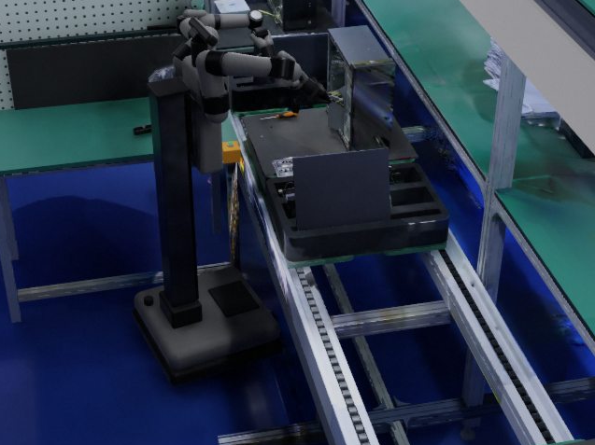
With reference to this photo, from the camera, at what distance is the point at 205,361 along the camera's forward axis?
14.340ft

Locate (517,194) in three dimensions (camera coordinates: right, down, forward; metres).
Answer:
(0.695, -0.088, 3.528)

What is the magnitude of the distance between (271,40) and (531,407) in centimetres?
185.2

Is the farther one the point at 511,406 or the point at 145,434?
the point at 145,434

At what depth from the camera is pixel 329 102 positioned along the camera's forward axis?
418.4 centimetres

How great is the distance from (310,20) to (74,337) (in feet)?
5.855

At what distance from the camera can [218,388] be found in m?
4.415

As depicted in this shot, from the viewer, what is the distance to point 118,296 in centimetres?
490.1

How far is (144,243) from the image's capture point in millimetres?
5236

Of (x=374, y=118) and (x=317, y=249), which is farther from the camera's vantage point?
(x=374, y=118)

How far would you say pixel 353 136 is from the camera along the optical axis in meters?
4.155

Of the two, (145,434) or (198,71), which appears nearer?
(198,71)

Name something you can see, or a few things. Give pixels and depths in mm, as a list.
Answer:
- black foam tray [429,221]: 3864 mm
- grey side panel [347,187]: 3824 mm
- open computer case [368,111]: 4108 mm

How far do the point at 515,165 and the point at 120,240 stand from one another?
2.232 metres

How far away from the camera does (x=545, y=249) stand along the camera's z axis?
3.281 m

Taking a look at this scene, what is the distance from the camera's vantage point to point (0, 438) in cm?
417.9

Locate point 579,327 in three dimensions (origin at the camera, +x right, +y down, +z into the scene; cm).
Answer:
(76.9, 28.8, 305.2)

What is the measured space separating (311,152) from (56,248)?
157.0 centimetres
